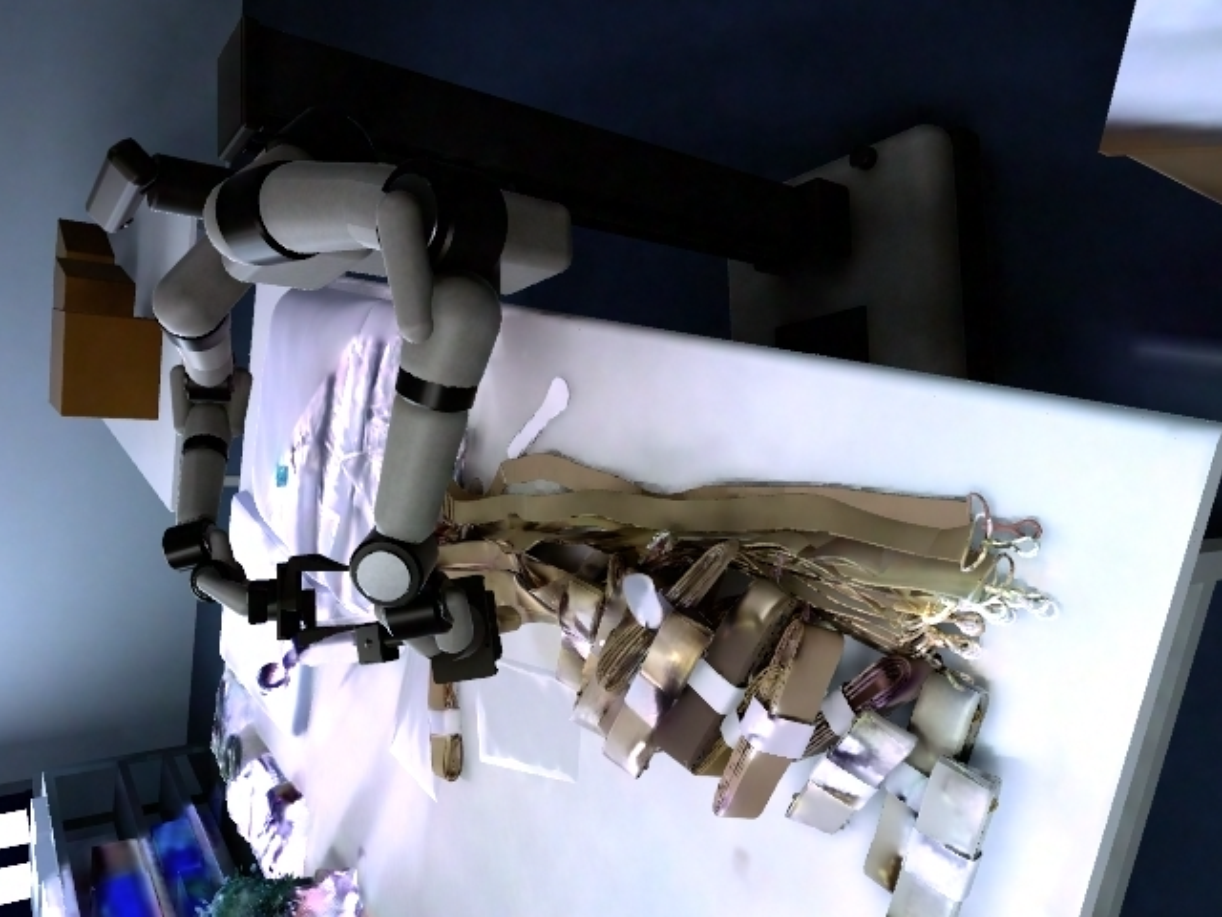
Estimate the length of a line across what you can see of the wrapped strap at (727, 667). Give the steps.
Real size ≈ 19.7 cm
Opposite edges: (672, 758), (778, 584)
Size in pixels = √((778 - 672)² + (758 - 584)²) = 204 px
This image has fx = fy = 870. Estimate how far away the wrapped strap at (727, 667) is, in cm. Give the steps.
Distance = focal length · real size / size in pixels = 870 · 19.7 / 204 = 84.0 cm
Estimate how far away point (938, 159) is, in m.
1.410
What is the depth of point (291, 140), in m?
0.828
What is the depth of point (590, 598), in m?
1.006
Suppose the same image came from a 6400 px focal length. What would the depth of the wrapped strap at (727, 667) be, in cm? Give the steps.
Distance = focal length · real size / size in pixels = 6400 · 19.7 / 204 = 618.0 cm
